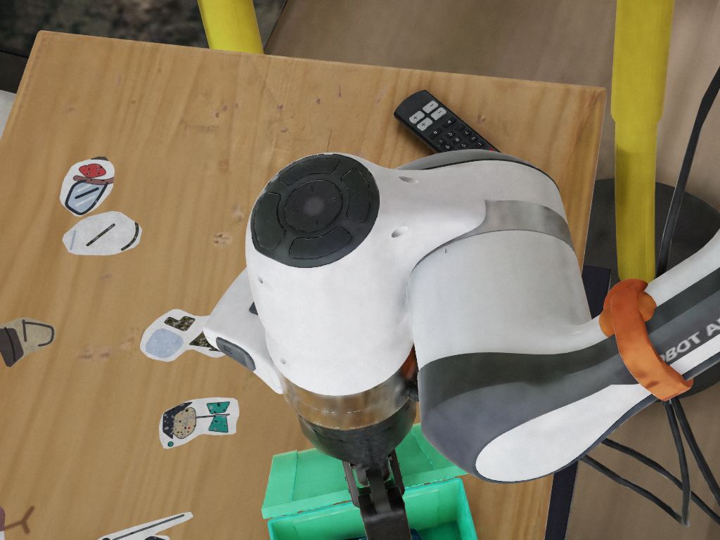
(1) The point at (245,381) — depth?
Solution: about 138 cm
(2) is the black remote control @ (453,136) nearer to camera compared to the point at (279,185)
True or false?
Solution: false
(3) Estimate the distance from the camera to the point at (405,350).
Solution: about 102 cm
(4) Is the point at (78,478) less than 92 cm from the camera? True or false?
Solution: false
(5) Judging from the image, how far is the point at (78,478) from the point at (279,185)?
Solution: about 48 cm
(6) Does the gap between the lens and the point at (365,153) exceed 90 cm? True or false?
Solution: true
